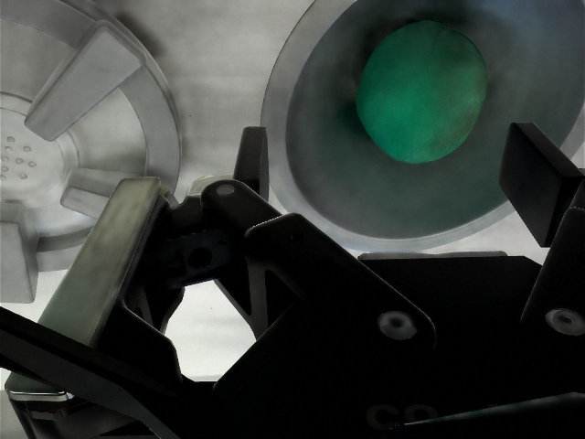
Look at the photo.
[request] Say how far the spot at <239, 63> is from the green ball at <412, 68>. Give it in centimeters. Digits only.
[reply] 8
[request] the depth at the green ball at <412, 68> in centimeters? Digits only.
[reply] 23
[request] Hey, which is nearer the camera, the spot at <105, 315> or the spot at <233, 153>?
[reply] spot at <105, 315>
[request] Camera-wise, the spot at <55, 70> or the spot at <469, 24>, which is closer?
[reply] spot at <55, 70>
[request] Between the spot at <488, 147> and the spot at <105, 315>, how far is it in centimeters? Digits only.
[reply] 26
